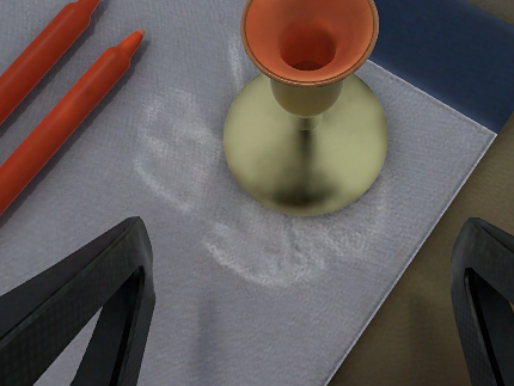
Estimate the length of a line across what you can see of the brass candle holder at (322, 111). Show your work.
Physical span ≈ 6.1 cm
Edges: (234, 99), (378, 99)
Apparent span = 378 - 234 = 144 px
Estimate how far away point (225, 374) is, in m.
0.145
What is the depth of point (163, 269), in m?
0.154
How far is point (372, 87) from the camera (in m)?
0.165
